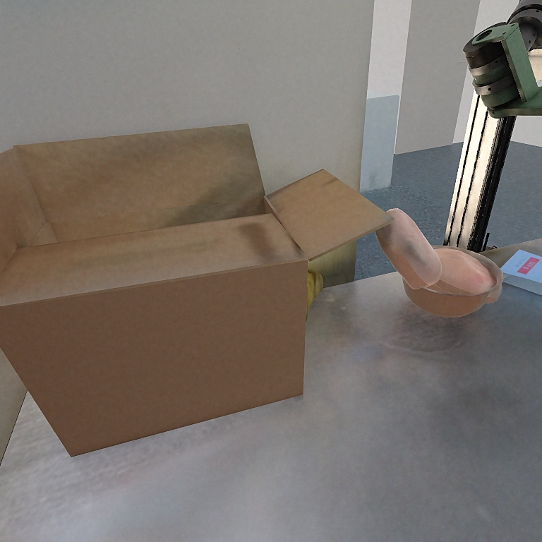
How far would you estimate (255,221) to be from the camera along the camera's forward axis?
0.490 metres

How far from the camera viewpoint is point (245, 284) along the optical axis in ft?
1.366

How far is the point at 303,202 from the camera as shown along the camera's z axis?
54.9cm

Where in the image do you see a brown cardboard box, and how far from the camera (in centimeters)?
(177,311), 41.2 centimeters

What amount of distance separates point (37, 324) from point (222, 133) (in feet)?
1.226

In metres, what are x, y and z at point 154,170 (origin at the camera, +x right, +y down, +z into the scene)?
(-0.186, -0.160, 0.557)

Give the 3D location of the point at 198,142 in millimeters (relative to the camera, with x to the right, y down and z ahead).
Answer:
(-115, -203, 556)

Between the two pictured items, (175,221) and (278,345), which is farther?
(175,221)

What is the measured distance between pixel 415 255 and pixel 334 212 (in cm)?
19.3

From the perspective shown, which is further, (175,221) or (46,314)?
(175,221)

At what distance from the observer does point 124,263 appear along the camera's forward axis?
0.415 meters

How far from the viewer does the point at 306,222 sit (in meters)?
0.495

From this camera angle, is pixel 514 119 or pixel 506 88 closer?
pixel 506 88

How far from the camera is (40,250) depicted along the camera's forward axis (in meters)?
0.445

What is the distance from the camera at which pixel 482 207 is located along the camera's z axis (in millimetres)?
1427

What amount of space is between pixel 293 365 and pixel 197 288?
7.67 inches

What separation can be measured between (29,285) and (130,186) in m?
0.234

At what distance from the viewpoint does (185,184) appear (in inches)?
22.81
